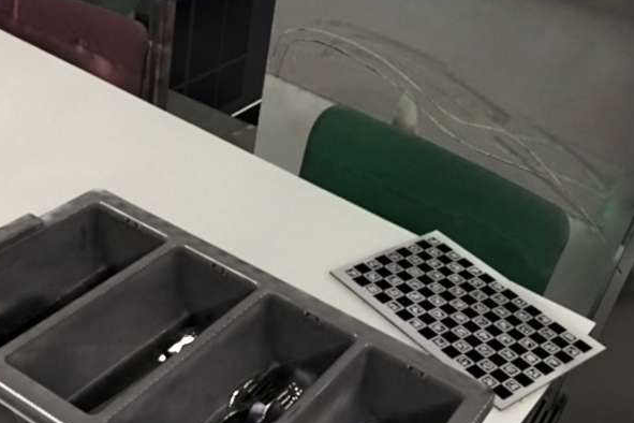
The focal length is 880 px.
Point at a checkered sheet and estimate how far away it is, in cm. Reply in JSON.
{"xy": [505, 318], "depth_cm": 113.3}
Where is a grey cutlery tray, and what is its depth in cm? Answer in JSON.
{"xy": [88, 259], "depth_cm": 106.1}
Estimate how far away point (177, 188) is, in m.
1.28
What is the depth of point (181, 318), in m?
1.03
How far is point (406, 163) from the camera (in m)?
1.46
